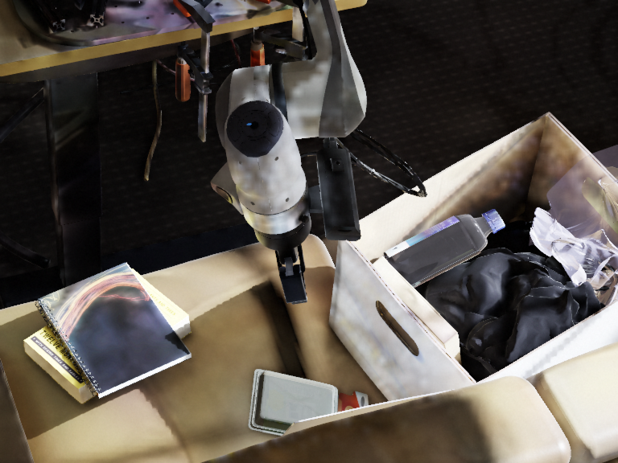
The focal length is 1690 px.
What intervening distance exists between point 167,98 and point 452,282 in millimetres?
1281

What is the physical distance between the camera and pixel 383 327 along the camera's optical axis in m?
2.411

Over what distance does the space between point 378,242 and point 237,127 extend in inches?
21.45

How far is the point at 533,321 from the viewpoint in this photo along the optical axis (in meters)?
2.340

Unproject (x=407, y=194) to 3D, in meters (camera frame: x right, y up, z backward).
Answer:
(0.142, 0.053, -2.435)

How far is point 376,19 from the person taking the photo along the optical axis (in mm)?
3810

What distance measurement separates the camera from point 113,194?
3395mm

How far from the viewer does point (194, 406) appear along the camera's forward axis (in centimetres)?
245.3

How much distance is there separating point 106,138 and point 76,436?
1.180m

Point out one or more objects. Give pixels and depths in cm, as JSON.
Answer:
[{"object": "dark spiral notebook", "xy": [125, 336], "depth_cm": 247.5}, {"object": "water bottle", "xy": [430, 252], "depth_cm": 246.7}]

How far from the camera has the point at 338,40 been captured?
6.778 feet

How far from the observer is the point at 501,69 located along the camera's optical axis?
3.726 metres

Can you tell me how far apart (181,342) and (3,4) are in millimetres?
624

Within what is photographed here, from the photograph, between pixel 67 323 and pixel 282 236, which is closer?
pixel 282 236

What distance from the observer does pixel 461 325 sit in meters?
2.426

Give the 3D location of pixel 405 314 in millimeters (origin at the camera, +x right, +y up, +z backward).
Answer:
(133, -115, -2323)

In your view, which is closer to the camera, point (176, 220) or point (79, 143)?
point (79, 143)

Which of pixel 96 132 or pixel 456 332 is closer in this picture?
pixel 456 332
